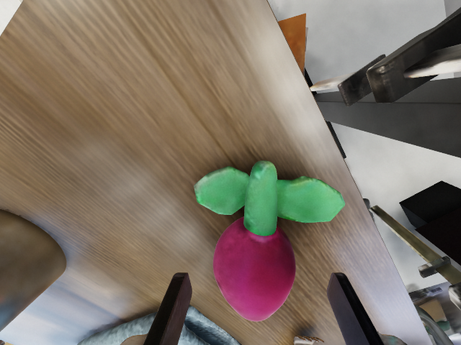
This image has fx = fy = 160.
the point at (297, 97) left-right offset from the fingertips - 2 cm right
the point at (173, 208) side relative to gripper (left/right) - left
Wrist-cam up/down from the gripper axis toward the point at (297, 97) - up
